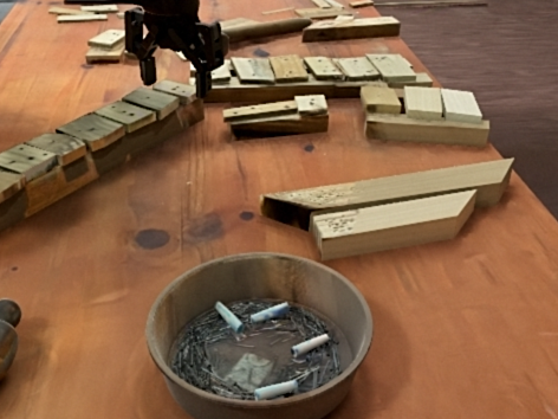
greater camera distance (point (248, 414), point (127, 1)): point (127, 1)
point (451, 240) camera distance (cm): 73.1
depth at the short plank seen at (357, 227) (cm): 69.9
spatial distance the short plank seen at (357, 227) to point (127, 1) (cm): 39.6
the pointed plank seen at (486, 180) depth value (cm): 77.8
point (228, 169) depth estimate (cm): 85.8
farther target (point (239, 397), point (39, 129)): point (39, 129)
